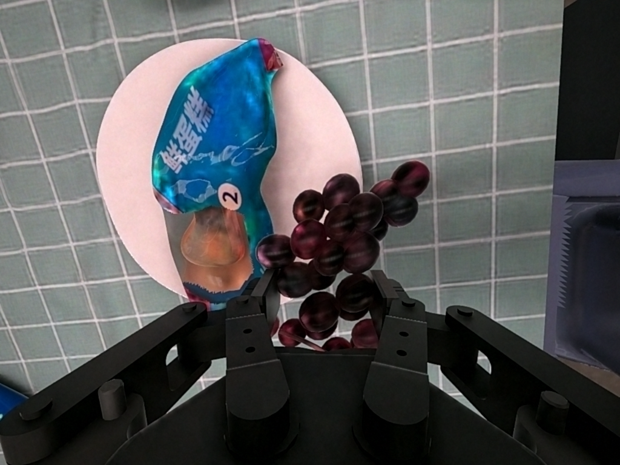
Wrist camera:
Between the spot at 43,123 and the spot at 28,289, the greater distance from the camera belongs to the spot at 28,289.
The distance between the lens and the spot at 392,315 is 10.0 cm.
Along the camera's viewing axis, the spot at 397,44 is 21.4 cm out.
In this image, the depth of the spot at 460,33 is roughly 21.0 cm.
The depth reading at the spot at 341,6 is 21.0 cm.
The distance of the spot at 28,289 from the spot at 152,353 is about 30.1 cm.
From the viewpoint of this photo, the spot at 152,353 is 8.2 cm away.
